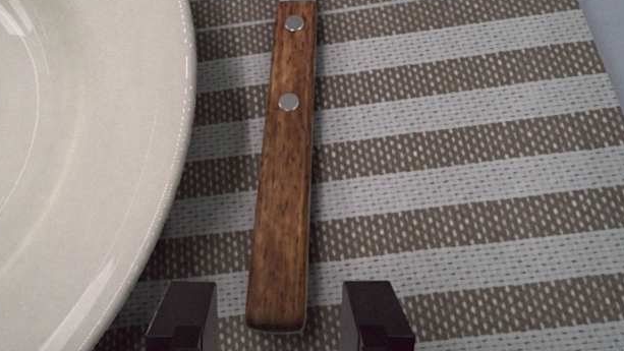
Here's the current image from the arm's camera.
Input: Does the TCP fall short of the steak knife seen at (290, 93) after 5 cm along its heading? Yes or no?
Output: yes
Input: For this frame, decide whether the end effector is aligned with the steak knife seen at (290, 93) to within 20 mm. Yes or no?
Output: no
